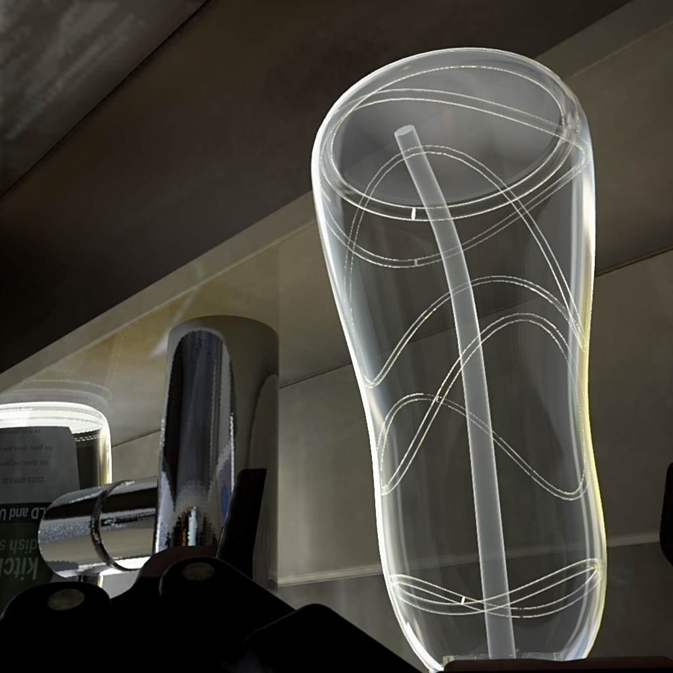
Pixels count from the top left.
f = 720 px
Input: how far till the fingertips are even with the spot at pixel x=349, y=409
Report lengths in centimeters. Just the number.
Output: 17.9
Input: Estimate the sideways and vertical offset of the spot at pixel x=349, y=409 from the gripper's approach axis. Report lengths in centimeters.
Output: left: 2.0 and down: 4.9
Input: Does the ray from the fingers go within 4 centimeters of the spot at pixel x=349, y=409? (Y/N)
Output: N
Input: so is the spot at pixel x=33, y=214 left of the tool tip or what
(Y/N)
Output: Y
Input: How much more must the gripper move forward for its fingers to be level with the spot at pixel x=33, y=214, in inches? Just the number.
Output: 11.5
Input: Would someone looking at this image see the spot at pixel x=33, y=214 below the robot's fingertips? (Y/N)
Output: N
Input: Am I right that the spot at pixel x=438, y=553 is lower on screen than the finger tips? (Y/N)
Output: Y
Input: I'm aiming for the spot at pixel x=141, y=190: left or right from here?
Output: left
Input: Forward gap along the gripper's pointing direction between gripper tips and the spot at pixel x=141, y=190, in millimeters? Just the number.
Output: 199
